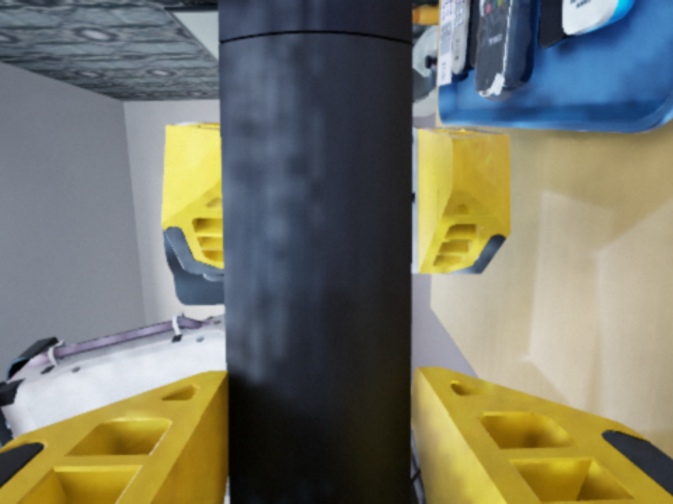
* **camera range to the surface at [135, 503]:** 0.054 m.
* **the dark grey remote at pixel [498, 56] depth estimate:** 0.320 m.
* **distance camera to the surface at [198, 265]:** 0.180 m.
